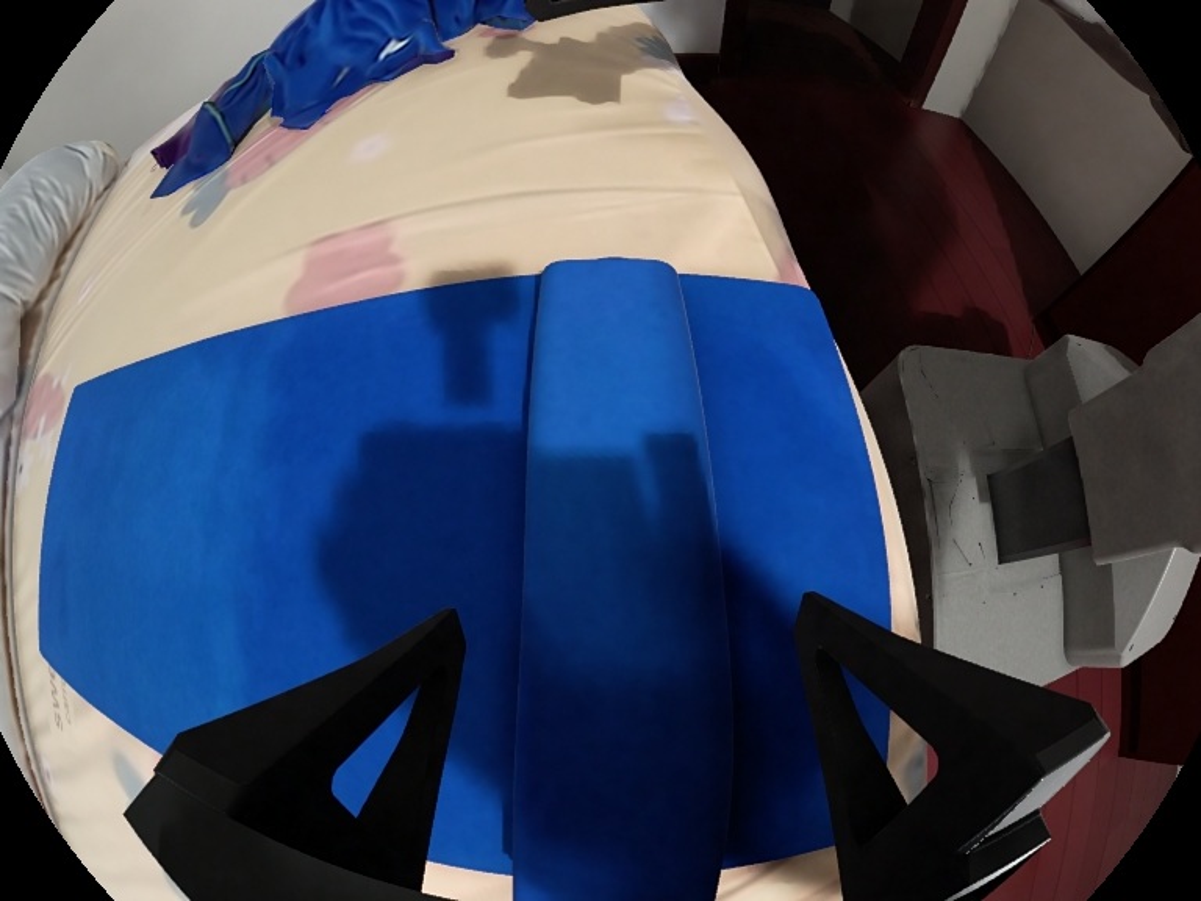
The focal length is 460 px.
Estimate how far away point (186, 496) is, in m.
0.201
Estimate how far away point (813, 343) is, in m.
0.210
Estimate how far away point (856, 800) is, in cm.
6.5
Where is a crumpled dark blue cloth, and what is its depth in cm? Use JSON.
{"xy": [216, 133], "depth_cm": 30.8}
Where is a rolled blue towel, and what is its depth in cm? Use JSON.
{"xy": [626, 795], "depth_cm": 12.2}
